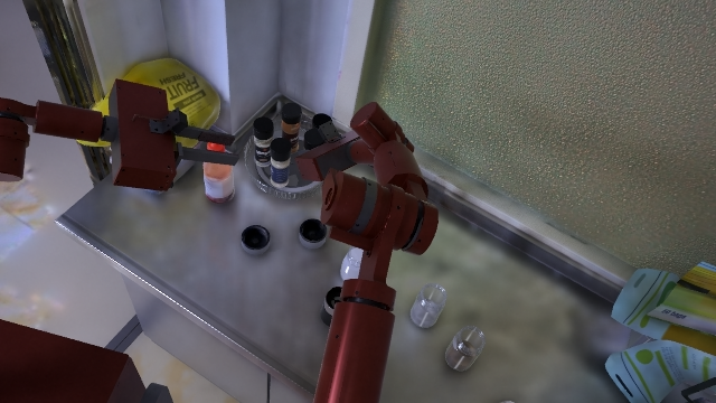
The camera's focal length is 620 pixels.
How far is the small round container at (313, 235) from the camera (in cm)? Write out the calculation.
Actual size ≈ 6.0 cm
Edges: (313, 218), (313, 248)
Size in pixels = 248 - 218 = 30 px
Depth = focal length * actual size / size in pixels = 620 * 6.0 / 30 = 124.0 cm
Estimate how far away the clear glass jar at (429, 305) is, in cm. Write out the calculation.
Actual size ≈ 5.0 cm
Edges: (416, 299), (441, 312)
Size in pixels = sqrt((441 - 416)^2 + (312 - 299)^2) = 28 px
Depth = focal length * actual size / size in pixels = 620 * 5.0 / 28 = 110.7 cm
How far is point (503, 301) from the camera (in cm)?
119.6
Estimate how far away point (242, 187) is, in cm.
127.1
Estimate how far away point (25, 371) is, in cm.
60.4
